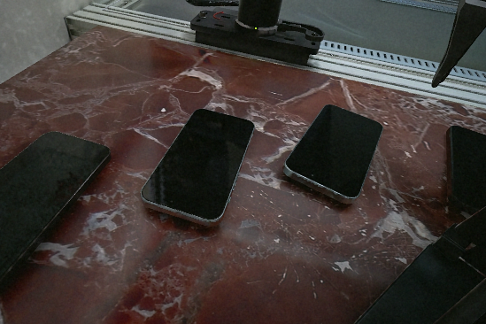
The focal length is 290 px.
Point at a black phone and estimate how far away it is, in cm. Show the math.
Position in the image: (341, 173)
Endpoints: (303, 135), (369, 167)
Apparent span = √((369 − 303)² + (167 − 135)²) = 73 px
Actual span ≈ 7.0 cm
Depth = focal length × actual span ÷ apparent span = 290 × 7.0 ÷ 73 = 27.8 cm
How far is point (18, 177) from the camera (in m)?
0.238
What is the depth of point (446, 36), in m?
0.603
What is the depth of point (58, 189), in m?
0.234
